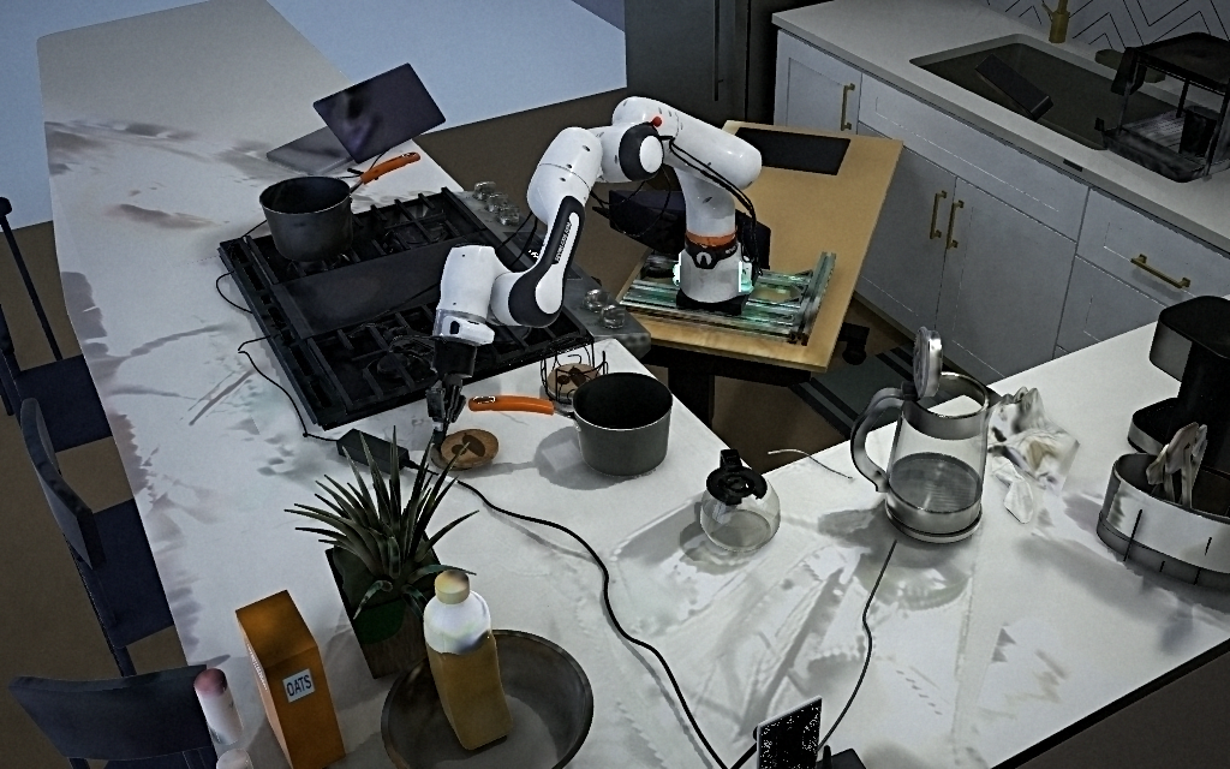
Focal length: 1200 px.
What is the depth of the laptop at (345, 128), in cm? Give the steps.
Actual span ≈ 43.4 cm
Edges: (277, 162), (426, 89)
Span in pixels = √((426 - 277)² + (162 - 89)²) = 166 px
Depth = focal length × actual span / span in pixels = 1200 × 43.4 / 166 = 313.7 cm
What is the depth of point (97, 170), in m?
3.111
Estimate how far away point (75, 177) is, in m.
3.079
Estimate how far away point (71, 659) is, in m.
2.951
